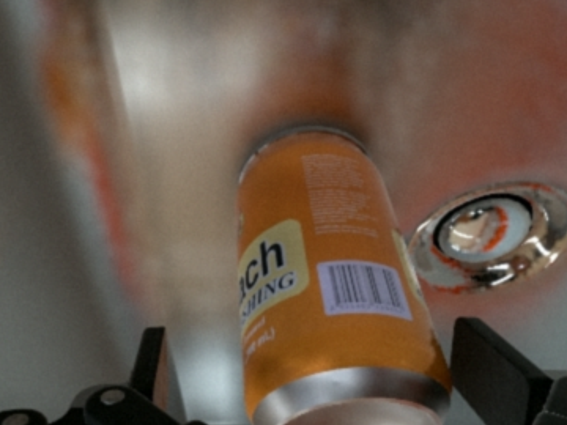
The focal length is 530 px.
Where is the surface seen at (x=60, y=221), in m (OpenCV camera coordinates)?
(-0.080, 0.003, 0.182)

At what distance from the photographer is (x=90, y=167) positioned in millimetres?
191

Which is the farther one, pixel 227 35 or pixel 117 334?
pixel 117 334

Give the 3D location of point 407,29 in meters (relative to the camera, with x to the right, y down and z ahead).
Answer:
(0.038, -0.057, 0.174)

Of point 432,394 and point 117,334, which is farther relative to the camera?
point 117,334

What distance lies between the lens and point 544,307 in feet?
0.95

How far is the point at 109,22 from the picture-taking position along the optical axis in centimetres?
16.2

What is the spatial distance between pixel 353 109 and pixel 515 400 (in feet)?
0.35

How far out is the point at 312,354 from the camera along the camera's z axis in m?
0.13

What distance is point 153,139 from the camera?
0.632 feet

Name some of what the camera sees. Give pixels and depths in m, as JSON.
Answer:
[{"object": "orange can", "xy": [326, 260], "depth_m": 0.146}]

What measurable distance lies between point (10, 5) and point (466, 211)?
19.7 centimetres

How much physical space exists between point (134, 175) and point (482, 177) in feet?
0.45

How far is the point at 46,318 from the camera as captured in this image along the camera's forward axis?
16.6cm

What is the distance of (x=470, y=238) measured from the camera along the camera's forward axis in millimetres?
250

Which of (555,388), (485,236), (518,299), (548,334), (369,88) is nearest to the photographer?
(555,388)

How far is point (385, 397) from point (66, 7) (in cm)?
14.0

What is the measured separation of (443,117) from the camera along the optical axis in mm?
200
